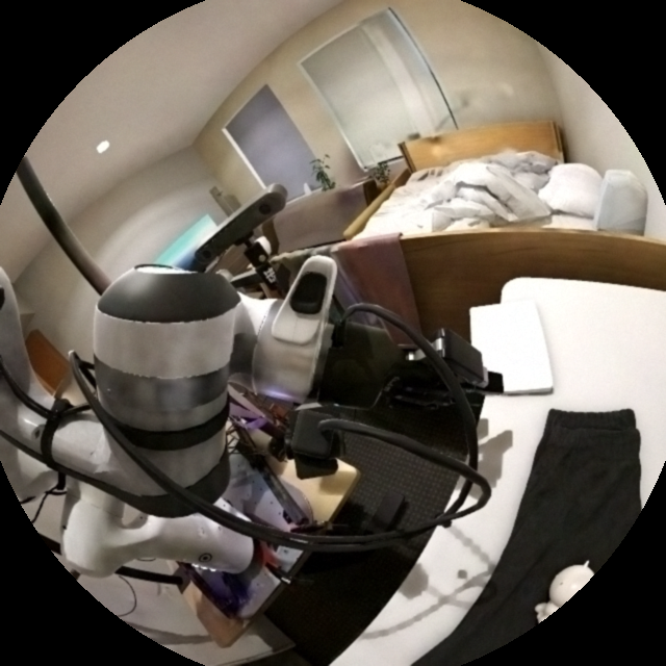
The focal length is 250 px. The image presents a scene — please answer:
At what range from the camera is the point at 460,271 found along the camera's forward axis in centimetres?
50.4

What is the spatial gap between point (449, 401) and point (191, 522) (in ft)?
1.63

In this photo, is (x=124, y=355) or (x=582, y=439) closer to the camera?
(x=124, y=355)

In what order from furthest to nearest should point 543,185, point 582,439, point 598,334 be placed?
point 543,185, point 598,334, point 582,439

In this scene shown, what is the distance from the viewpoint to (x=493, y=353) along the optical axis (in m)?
0.29

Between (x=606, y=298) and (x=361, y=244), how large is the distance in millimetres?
559

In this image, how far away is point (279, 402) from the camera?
1.81 metres

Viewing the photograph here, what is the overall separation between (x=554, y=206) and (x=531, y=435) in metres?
1.20

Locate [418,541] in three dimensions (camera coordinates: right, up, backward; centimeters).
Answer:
(38.0, -92.3, -76.3)

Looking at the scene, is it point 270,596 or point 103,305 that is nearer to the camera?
point 103,305

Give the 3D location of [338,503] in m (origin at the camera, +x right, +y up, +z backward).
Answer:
(0.012, -0.364, -0.439)

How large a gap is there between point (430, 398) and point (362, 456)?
115.9 cm

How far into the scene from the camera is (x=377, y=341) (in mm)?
192

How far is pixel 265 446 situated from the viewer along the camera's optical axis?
0.62 m

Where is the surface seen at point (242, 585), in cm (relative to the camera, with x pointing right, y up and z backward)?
(-21.4, -60.1, -33.3)

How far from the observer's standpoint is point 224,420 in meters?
0.14

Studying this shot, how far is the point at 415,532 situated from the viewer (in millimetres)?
100

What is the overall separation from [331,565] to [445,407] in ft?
3.07

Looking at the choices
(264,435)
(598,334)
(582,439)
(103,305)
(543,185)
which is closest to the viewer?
(103,305)

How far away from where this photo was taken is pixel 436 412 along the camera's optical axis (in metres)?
1.17

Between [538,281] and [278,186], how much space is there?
1.464ft

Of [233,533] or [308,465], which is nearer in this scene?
[308,465]

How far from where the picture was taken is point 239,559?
1.102 feet
